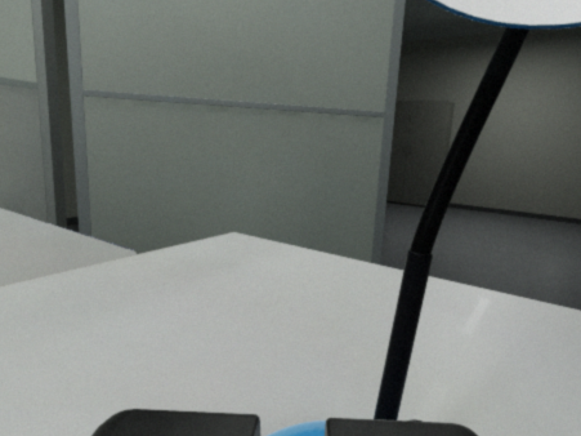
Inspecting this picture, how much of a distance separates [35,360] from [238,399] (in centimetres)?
17.8

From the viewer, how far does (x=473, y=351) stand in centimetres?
35.0

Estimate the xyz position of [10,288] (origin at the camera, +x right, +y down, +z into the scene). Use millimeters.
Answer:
(-331, 84, 464)

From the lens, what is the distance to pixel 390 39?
1132 mm

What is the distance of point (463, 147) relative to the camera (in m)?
0.169

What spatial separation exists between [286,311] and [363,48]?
972mm

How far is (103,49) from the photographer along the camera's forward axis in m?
1.076

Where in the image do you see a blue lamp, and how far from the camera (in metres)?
(536,10), 0.099 metres

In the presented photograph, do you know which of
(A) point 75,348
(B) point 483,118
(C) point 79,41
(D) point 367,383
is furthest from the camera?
(C) point 79,41

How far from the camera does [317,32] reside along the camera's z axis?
3.647ft

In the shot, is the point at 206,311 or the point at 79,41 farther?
the point at 79,41

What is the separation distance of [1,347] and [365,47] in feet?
3.687

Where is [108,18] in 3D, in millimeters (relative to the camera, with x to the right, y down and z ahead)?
(-498, -550, 1062)

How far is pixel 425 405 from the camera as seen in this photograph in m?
0.273

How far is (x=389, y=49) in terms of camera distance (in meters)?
1.137

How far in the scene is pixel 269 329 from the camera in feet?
1.253

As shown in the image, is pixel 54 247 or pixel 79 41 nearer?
pixel 54 247

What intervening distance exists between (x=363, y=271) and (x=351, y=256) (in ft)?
2.288
